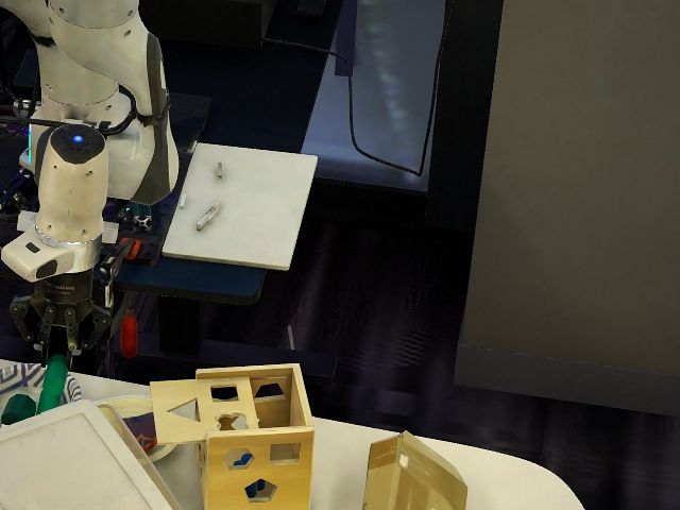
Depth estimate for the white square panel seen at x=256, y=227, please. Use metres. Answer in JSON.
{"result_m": 2.91}
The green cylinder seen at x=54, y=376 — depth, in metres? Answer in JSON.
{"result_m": 2.67}
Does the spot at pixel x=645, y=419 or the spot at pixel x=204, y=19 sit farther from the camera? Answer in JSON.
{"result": "spot at pixel x=645, y=419"}
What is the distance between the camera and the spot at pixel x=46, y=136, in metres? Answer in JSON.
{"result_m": 2.60}
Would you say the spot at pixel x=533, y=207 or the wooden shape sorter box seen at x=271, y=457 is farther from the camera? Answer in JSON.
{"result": "spot at pixel x=533, y=207"}
